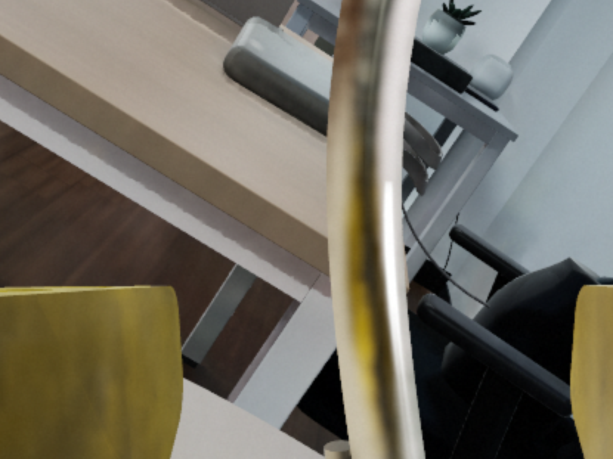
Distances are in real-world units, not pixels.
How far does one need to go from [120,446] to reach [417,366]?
1.472 metres

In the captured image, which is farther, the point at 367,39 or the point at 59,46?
the point at 59,46

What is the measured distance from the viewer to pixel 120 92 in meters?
0.843

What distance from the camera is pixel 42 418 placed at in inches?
2.58

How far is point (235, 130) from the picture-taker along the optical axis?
962 mm

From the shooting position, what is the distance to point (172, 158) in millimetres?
808

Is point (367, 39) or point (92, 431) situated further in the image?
point (367, 39)

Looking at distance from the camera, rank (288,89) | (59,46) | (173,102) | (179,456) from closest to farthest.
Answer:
(179,456) → (59,46) → (173,102) → (288,89)

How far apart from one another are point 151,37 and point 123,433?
1.076m

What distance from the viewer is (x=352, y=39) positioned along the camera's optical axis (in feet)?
0.335

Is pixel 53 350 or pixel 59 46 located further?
pixel 59 46

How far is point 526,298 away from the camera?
1470 millimetres

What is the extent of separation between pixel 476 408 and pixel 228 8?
0.785m

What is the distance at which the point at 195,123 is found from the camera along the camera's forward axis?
2.946ft

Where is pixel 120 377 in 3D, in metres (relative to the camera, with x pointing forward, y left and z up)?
(0.083, 0.016, -0.013)

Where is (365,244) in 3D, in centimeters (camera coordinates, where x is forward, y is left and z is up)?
(10.5, -0.7, -0.2)

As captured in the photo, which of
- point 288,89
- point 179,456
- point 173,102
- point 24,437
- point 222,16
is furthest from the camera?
point 222,16

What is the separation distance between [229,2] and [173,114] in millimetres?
759

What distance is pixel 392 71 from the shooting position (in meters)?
0.102

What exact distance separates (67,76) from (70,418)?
76.0cm

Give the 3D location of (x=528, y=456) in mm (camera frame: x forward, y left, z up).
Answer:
(1446, -341, -350)

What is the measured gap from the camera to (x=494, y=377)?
4.065 feet
